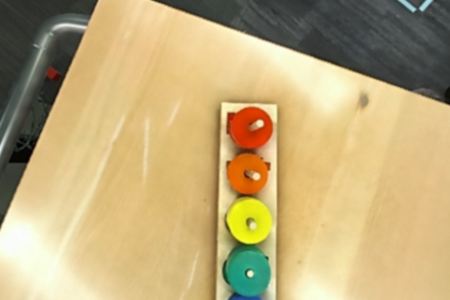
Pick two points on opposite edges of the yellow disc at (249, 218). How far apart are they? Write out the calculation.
Physical size ≈ 3.8 cm
Opposite edges: (249, 197), (249, 243)
Size in pixels = 243 - 197 = 46 px
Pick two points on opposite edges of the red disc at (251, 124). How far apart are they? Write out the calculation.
Physical size ≈ 3.7 cm
Opposite edges: (251, 106), (251, 148)
Size in pixels = 148 - 106 = 42 px
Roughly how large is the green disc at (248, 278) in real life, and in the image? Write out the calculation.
Physical size ≈ 3.9 cm
Opposite edges: (248, 247), (248, 296)
Size in pixels = 296 - 247 = 49 px
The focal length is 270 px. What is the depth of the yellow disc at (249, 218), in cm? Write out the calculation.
Depth = focal length × physical size / size in pixels = 270 × 3.8 / 46 = 22.3 cm
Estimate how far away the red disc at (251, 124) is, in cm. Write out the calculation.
Depth = focal length × physical size / size in pixels = 270 × 3.7 / 42 = 23.8 cm
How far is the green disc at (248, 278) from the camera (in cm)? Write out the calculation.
Depth = focal length × physical size / size in pixels = 270 × 3.9 / 49 = 21.5 cm
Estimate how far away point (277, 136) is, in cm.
26.6
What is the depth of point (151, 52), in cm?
27.6
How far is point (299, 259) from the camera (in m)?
0.255
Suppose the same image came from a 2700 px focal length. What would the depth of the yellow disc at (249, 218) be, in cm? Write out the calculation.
Depth = focal length × physical size / size in pixels = 2700 × 3.8 / 46 = 223.0 cm
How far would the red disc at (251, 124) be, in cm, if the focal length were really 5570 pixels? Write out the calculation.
Depth = focal length × physical size / size in pixels = 5570 × 3.7 / 42 = 490.7 cm
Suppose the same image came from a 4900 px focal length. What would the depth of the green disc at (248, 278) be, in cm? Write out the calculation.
Depth = focal length × physical size / size in pixels = 4900 × 3.9 / 49 = 390.0 cm
